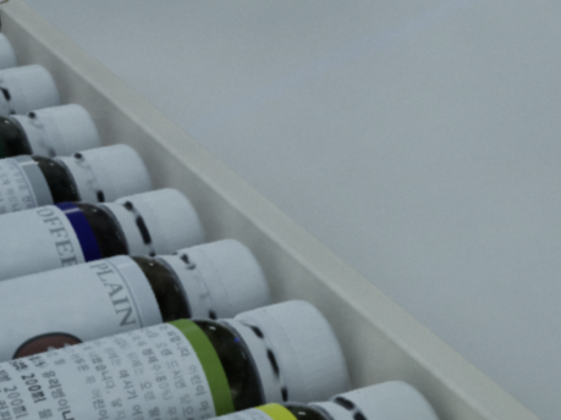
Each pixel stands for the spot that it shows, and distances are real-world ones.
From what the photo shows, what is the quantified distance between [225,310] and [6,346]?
0.112 feet

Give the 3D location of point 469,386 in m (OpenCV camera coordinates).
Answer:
(0.025, 0.023, 0.227)

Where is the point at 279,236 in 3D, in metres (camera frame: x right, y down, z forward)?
(0.000, 0.004, 0.271)

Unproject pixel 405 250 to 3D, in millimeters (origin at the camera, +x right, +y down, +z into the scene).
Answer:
(24, 8, 329)

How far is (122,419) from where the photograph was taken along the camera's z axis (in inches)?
9.17

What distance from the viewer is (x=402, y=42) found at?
0.444 m

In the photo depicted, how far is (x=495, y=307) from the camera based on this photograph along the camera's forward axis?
0.308 metres

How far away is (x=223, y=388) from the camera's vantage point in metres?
0.239

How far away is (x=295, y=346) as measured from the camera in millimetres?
247

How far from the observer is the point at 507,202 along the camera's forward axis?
1.149 ft

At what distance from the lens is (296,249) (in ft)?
0.873

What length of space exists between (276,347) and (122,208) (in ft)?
0.171

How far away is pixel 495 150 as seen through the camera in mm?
376

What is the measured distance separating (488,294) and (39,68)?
0.103 meters

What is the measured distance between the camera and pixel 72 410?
0.231 meters

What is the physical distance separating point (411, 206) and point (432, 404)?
11.9 cm
